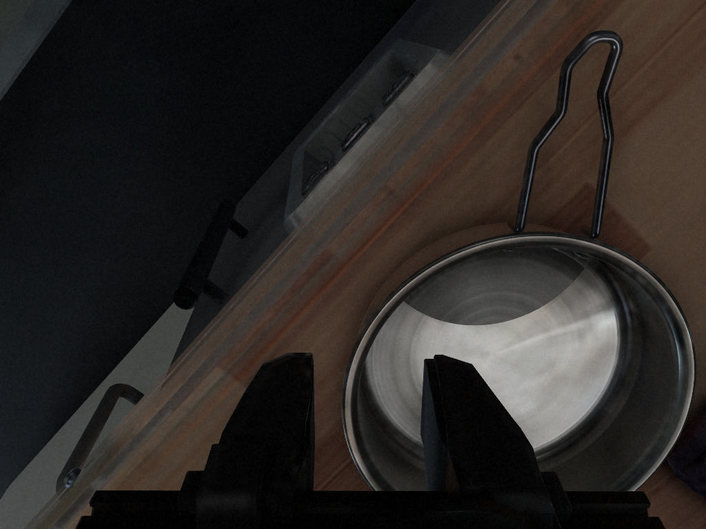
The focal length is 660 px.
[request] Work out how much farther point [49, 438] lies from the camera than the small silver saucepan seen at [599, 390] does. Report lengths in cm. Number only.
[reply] 60.0
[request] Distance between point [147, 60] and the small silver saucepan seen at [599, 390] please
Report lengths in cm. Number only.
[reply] 58.9
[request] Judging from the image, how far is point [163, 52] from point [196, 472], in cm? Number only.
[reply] 62.1
